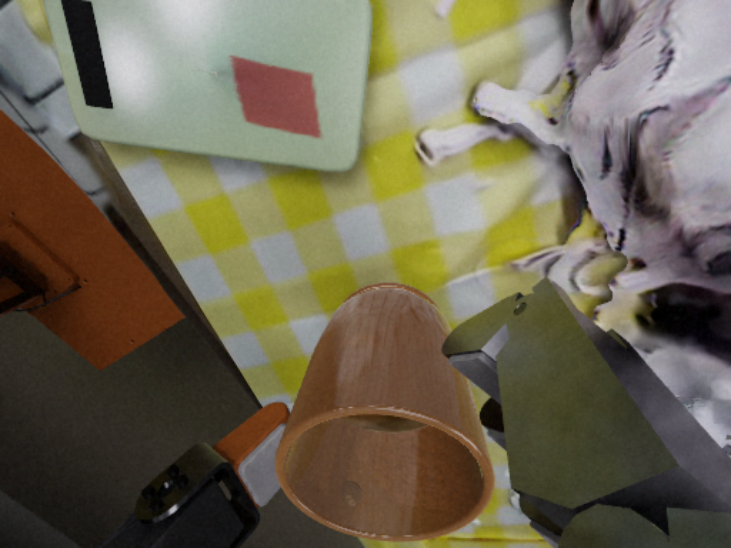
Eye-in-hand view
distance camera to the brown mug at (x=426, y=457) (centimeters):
14.9
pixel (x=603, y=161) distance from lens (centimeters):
15.6
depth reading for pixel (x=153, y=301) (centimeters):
74.5
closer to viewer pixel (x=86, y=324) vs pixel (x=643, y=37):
pixel (x=643, y=37)
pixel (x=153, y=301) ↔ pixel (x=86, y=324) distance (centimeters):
21.4
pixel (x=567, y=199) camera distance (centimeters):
17.7
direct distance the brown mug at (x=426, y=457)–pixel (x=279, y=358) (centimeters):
13.6
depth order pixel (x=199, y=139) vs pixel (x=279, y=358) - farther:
pixel (x=279, y=358)
